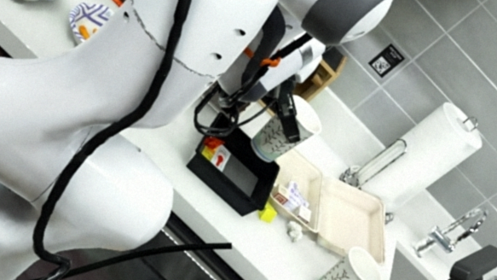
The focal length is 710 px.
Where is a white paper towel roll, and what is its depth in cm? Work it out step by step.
Location: (433, 134)
Opposite edges: (399, 139), (434, 181)
Size in the image = √((434 - 399)² + (181 - 139)²) = 55 px
Real size ≈ 13.3 cm
Distance = focal length · real size / size in the image = 710 · 13.3 / 55 = 171.7 cm
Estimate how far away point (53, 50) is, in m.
1.257
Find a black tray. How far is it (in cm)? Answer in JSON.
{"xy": [253, 189], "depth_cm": 144.6}
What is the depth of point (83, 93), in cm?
63.8
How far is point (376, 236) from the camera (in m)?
1.586
